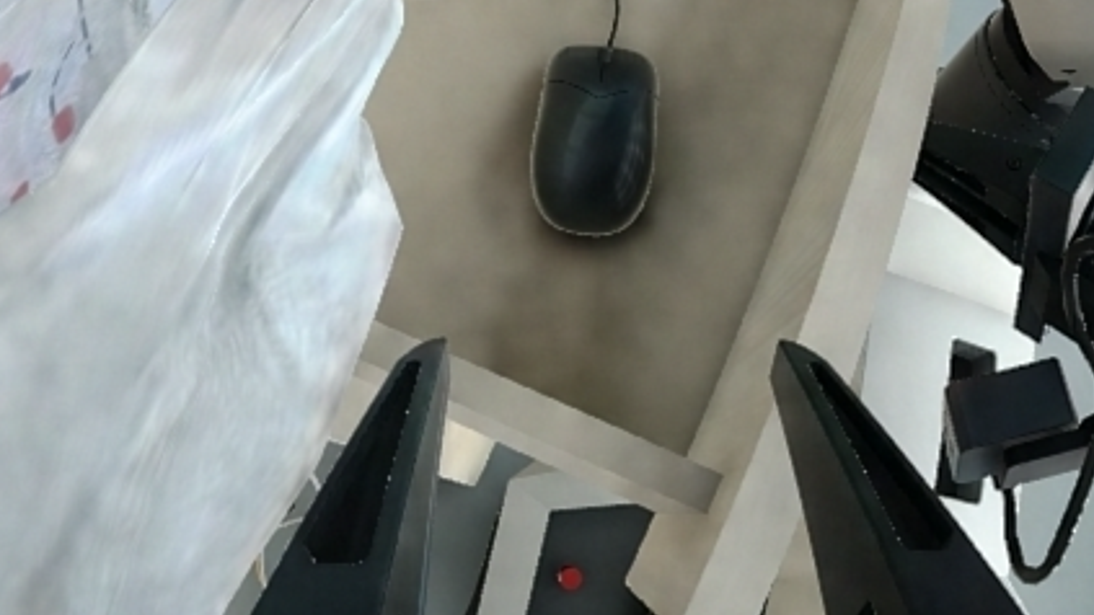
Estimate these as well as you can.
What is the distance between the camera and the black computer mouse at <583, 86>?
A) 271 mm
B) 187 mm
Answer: A
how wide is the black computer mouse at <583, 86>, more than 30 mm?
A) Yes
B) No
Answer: A
